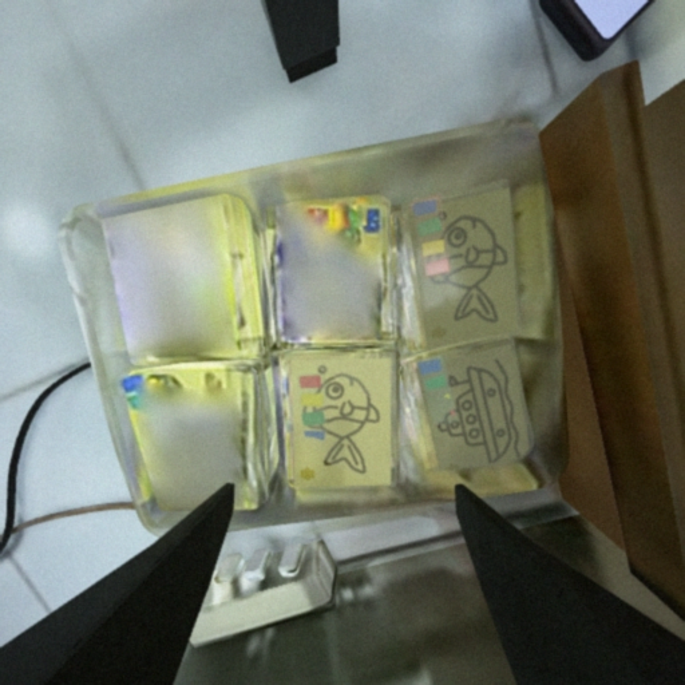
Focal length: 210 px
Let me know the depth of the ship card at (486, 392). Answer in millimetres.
184 millimetres
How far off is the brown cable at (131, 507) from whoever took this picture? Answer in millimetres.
253 millimetres
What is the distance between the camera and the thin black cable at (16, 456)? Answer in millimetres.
250 millimetres
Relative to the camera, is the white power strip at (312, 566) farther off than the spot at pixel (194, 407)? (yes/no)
yes
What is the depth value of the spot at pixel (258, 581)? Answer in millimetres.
236 millimetres
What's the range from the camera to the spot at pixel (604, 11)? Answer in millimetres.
174 millimetres
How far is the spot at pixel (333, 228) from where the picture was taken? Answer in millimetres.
176 millimetres
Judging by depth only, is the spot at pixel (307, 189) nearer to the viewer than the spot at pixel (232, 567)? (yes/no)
yes
